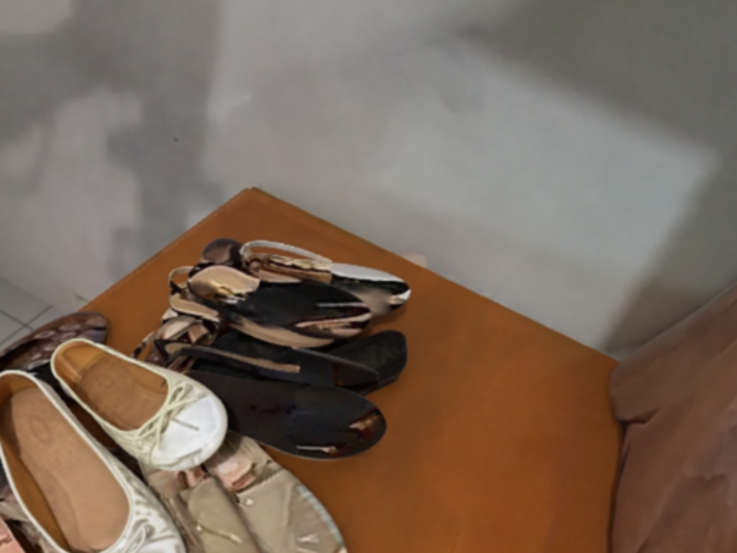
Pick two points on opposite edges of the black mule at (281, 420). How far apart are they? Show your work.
Actual size ≈ 7.3 cm
Edge pixels: (278, 449), (286, 382)
Size in the image = √((286 − 278)² + (449 − 382)²) = 67 px
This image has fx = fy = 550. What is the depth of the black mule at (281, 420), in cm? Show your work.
Distance from the camera = focal length × actual size ÷ size in the image = 550 × 7.3 ÷ 67 = 59.9 cm
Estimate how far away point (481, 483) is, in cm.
66.9
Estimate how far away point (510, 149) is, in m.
0.712
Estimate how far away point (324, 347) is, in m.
0.741
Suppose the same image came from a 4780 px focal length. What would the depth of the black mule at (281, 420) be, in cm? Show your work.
Distance from the camera = focal length × actual size ÷ size in the image = 4780 × 7.3 ÷ 67 = 520.8 cm
